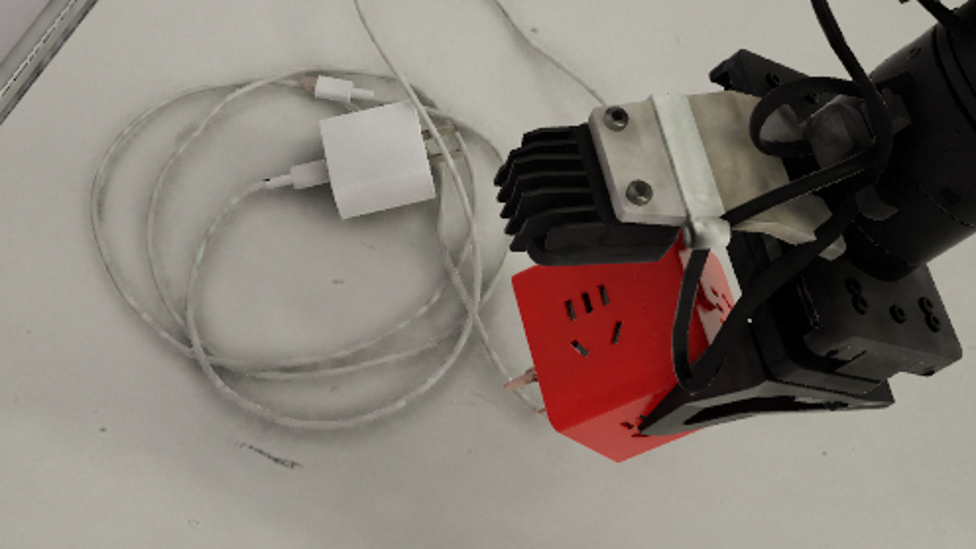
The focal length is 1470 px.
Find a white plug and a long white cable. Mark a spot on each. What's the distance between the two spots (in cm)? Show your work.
White plug: at (363, 154), depth ≈ 63.0 cm
Long white cable: at (453, 274), depth ≈ 63.0 cm
Offset in the image plane ≈ 6.4 cm
Depth offset = 63.0 − 63.0 = 0.0 cm
Distance = √(offset in the image plane² + depth offset²) = √(6.4² + 0.0²) = 6.4 cm
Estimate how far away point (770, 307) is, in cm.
42.9
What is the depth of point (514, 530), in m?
0.591
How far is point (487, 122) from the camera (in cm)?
67.4
